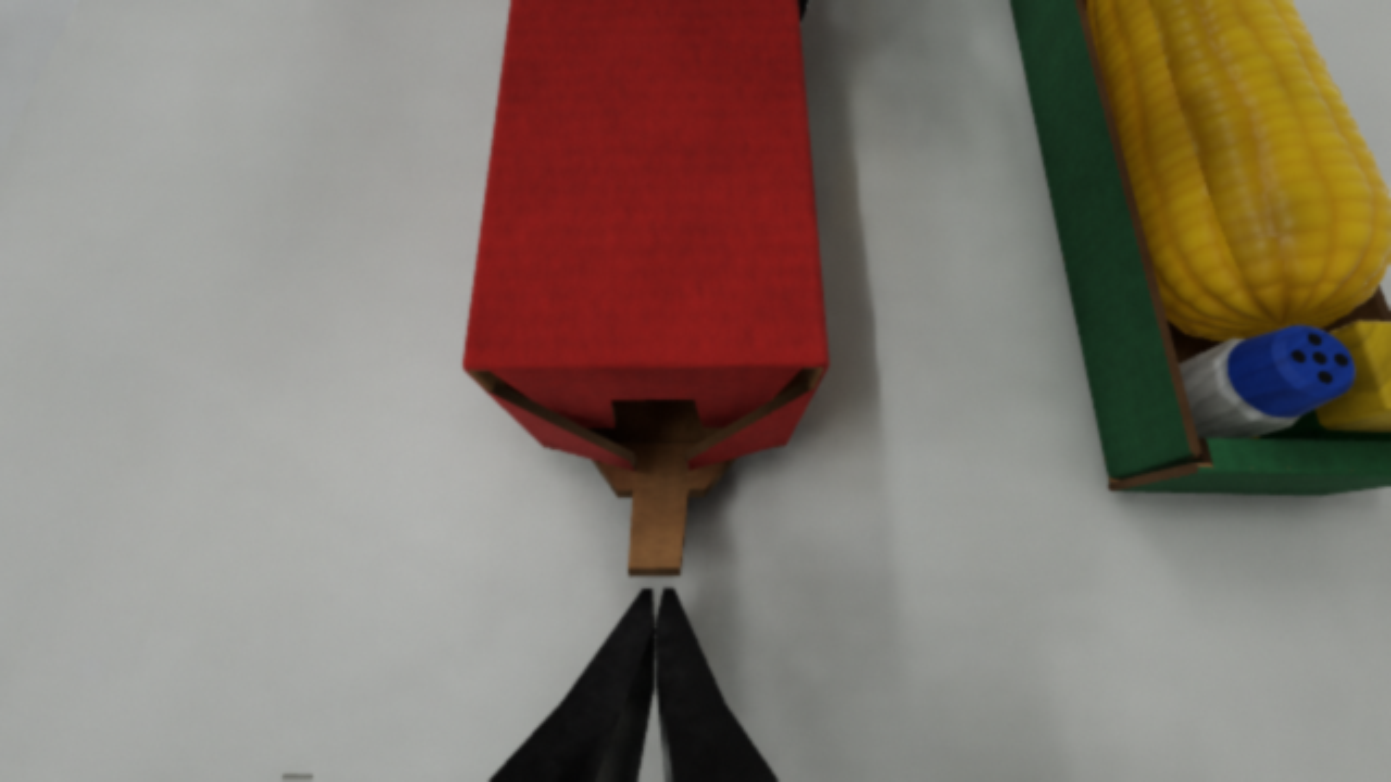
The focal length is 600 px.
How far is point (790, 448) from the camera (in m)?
0.175
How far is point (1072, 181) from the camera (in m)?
0.189
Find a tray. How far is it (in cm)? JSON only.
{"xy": [1159, 439], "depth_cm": 15.1}
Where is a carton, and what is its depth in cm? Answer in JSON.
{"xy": [685, 183], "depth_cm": 12.6}
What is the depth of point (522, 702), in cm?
15.4
